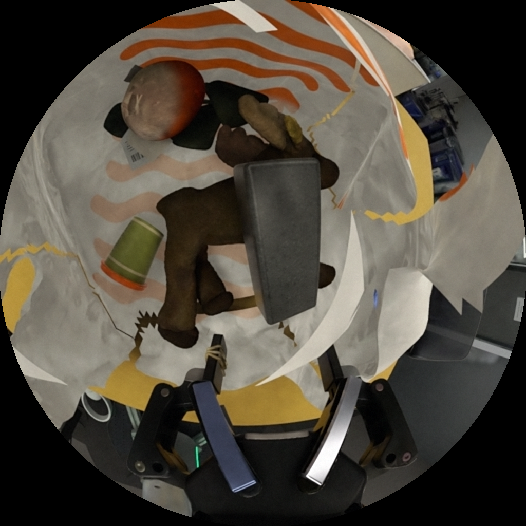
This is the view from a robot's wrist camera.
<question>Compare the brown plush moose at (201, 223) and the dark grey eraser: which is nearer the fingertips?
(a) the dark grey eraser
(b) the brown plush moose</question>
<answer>a</answer>
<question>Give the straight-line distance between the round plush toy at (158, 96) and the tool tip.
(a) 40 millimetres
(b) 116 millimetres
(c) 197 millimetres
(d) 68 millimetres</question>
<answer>c</answer>
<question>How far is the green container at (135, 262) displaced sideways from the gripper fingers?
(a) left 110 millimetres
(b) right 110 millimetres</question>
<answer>a</answer>
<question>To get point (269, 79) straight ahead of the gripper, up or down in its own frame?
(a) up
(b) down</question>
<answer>a</answer>
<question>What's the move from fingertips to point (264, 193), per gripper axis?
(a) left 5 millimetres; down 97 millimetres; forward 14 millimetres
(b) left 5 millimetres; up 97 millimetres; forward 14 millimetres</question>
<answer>b</answer>
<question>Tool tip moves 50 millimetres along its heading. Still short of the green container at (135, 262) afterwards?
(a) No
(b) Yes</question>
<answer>a</answer>
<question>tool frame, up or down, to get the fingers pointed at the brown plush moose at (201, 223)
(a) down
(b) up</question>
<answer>b</answer>
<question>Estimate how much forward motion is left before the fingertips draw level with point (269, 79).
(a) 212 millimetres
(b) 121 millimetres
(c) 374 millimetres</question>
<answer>b</answer>
